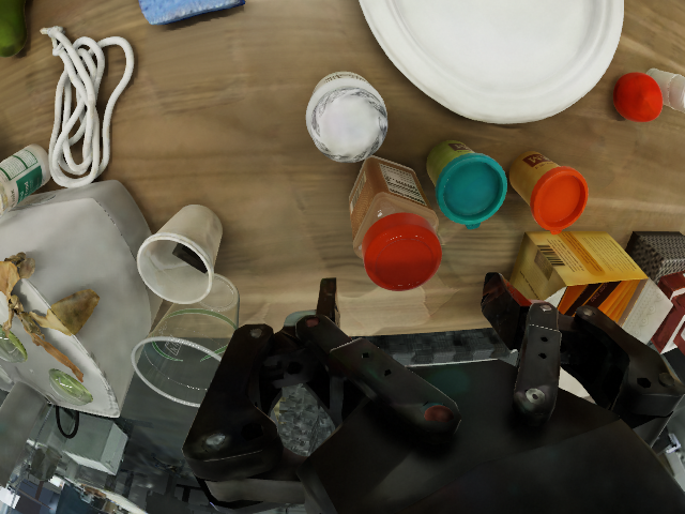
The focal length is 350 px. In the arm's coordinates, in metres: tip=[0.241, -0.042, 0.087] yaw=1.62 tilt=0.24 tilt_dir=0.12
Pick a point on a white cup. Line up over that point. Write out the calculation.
White cup: at (197, 284)
Going straight down, the gripper lands at: (402, 261)
Error right in the image ~ -0.149 m
Error up in the image ~ -0.063 m
Image right, in the arm's axes = (cos(yaw), sin(yaw)) = (cos(1.62), sin(1.62)) = (-0.049, 0.999)
Image up, in the arm's axes = (-sin(yaw), cos(yaw)) = (-0.999, -0.049)
Move = error right * image right + error up * image up = -0.149 * (-0.049, 0.999) + (-0.063) * (-0.999, -0.049) = (0.070, -0.146) m
New position = tip + move = (0.241, -0.042) + (0.070, -0.146) = (0.311, -0.188) m
Distance to move = sqrt(0.070**2 + (-0.146)**2) = 0.162 m
Already lined up (within 0.02 m)? 0.162 >= 0.02, so no
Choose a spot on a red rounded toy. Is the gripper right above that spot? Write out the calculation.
Red rounded toy: at (638, 100)
Going straight down, the gripper lands at: (402, 261)
Error right in the image ~ 0.206 m
Error up in the image ~ 0.103 m
Image right, in the arm's axes = (cos(yaw), sin(yaw)) = (cos(1.62), sin(1.62)) = (-0.049, 0.999)
Image up, in the arm's axes = (-sin(yaw), cos(yaw)) = (-0.999, -0.049)
Move = error right * image right + error up * image up = 0.206 * (-0.049, 0.999) + 0.103 * (-0.999, -0.049) = (-0.113, 0.201) m
New position = tip + move = (0.241, -0.042) + (-0.113, 0.201) = (0.128, 0.159) m
Distance to move = sqrt((-0.113)**2 + 0.201**2) = 0.231 m
Lined up (within 0.02 m)? 0.231 >= 0.02, so no
